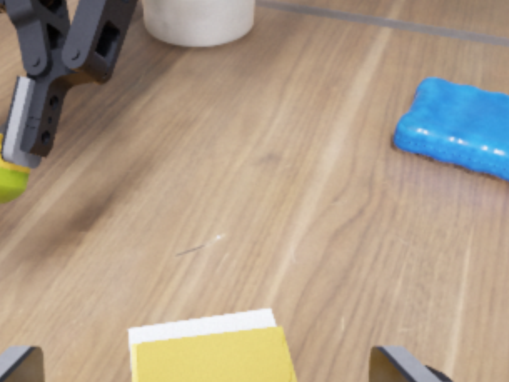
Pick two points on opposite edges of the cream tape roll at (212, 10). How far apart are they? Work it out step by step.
Physical size ≈ 11.4 cm
Edges: (141, 0), (254, 0)
Apparent size = 254 − 141 = 113 px
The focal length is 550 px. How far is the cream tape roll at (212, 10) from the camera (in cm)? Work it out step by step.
Depth = focal length × physical size / apparent size = 550 × 11.4 / 113 = 55.5 cm
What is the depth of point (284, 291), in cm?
34.2
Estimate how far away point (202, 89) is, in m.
0.502
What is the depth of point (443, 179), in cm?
41.3
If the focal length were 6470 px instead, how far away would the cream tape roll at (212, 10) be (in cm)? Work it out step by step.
Depth = focal length × physical size / apparent size = 6470 × 11.4 / 113 = 652.7 cm
